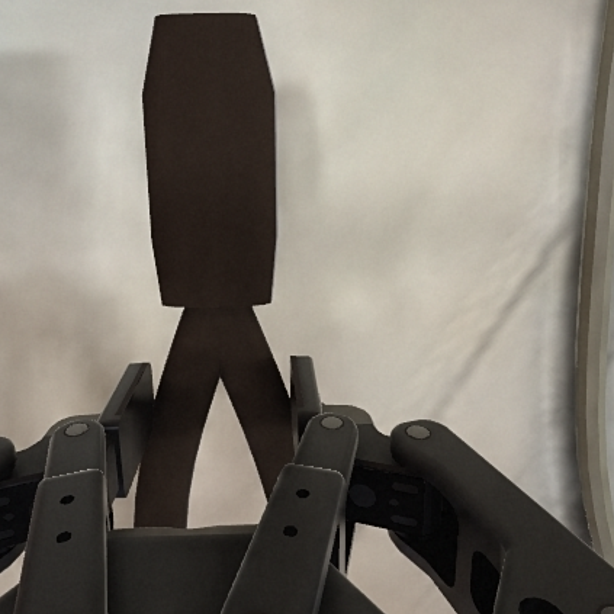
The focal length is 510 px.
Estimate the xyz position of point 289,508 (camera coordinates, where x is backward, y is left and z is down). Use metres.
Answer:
(-0.090, 0.004, 0.033)

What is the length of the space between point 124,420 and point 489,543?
87 mm

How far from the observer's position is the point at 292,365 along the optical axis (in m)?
0.155

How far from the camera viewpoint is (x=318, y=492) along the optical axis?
9.4 cm

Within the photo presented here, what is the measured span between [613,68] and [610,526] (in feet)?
0.686

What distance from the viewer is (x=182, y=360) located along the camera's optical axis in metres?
0.156

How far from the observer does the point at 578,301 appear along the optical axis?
0.789 feet

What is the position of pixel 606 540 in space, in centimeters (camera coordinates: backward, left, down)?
(-27.2, -14.1, 10.9)

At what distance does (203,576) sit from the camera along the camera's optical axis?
8.5 cm

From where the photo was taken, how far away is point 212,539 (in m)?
0.092

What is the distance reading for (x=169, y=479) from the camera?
0.552 ft

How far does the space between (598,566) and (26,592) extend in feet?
0.273

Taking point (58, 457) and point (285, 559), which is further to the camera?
point (58, 457)

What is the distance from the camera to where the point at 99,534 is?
8.4cm

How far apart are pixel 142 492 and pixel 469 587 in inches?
4.23

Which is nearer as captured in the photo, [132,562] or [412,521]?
[132,562]

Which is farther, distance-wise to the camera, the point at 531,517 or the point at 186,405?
the point at 186,405

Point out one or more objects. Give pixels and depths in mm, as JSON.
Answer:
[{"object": "dark brown pliers", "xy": [192, 105], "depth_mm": 130}]
